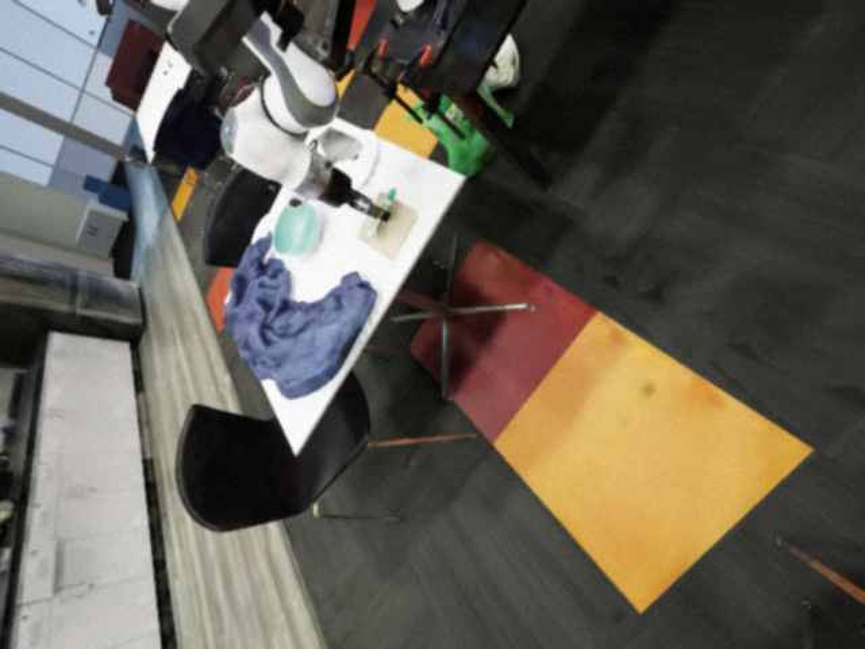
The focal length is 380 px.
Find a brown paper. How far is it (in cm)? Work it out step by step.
Position in the image: (388, 238)
Opposite edges: (375, 245), (400, 201)
Apparent size = sqrt((400 - 375)^2 + (245 - 201)^2) = 51 px
True size: about 11.6 cm
Depth = focal length * true size / apparent size = 380 * 11.6 / 51 = 86.4 cm
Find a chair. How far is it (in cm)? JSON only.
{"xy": [246, 463], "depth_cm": 128.5}
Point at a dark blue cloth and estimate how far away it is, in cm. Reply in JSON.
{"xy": [326, 333], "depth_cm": 83.4}
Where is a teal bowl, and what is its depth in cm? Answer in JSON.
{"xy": [296, 233], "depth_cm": 114.7}
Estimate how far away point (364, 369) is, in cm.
194.1
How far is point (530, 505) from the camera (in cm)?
127.1
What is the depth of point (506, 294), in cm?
150.0
